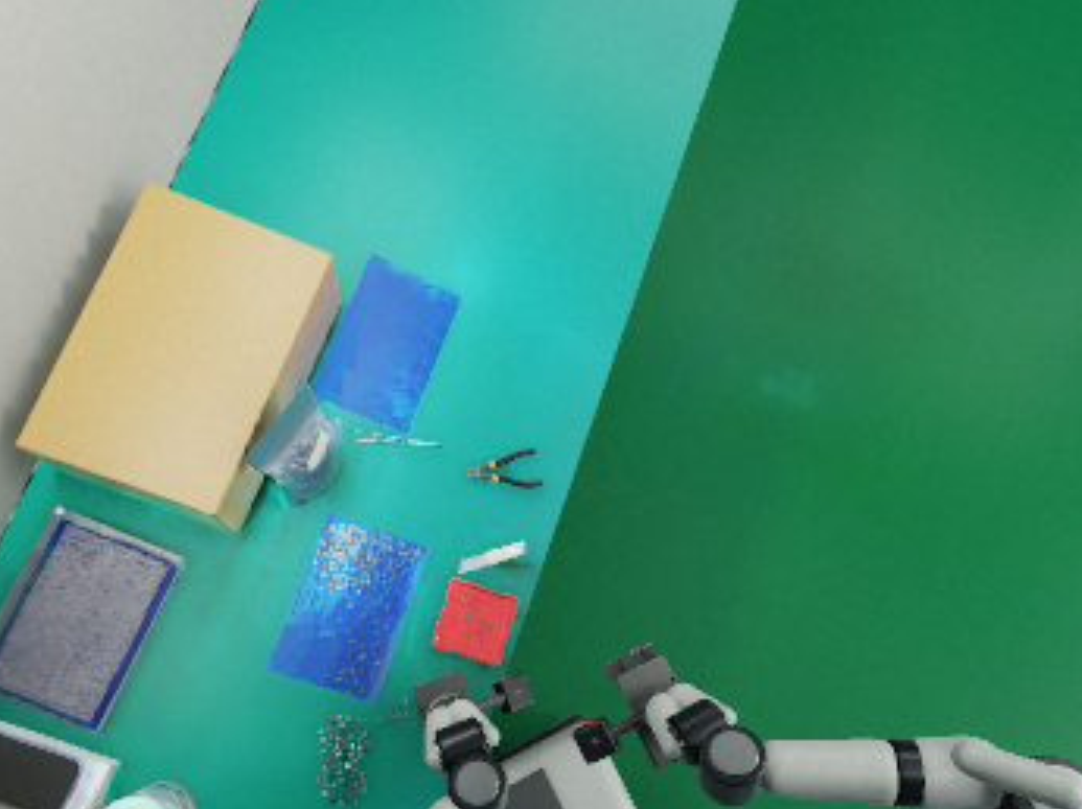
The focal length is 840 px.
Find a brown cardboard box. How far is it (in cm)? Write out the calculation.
Location: (186, 396)
Edge pixels: (124, 494), (246, 219)
Size in the image = sqrt((246 - 124)^2 + (494 - 219)^2) = 301 px
True size: about 38.3 cm
Depth = focal length * true size / size in the image = 840 * 38.3 / 301 = 106.9 cm
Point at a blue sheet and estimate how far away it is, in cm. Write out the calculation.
Location: (308, 638)
Edge pixels: (298, 591), (401, 627)
Size in the image = sqrt((401 - 298)^2 + (627 - 591)^2) = 109 px
True size: about 15.0 cm
Depth = focal length * true size / size in the image = 840 * 15.0 / 109 = 115.6 cm
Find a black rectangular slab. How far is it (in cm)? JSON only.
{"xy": [10, 763], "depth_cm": 102.6}
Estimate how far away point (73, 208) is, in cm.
100.8
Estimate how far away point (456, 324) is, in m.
1.248
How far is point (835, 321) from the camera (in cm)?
217.8
